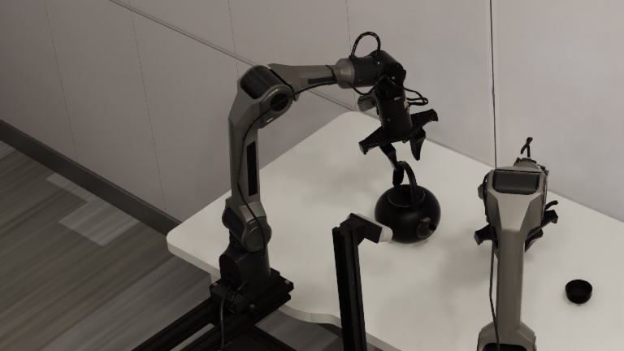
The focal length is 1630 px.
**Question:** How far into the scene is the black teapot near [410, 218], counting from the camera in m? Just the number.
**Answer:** 3.25

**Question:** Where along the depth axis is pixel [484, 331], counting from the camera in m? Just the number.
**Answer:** 2.71

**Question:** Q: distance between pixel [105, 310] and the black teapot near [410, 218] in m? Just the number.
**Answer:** 1.40

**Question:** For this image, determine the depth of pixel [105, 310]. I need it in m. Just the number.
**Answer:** 4.39

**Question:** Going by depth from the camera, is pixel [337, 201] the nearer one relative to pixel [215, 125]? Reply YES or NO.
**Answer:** YES

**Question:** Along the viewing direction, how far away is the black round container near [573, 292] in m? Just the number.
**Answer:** 3.12

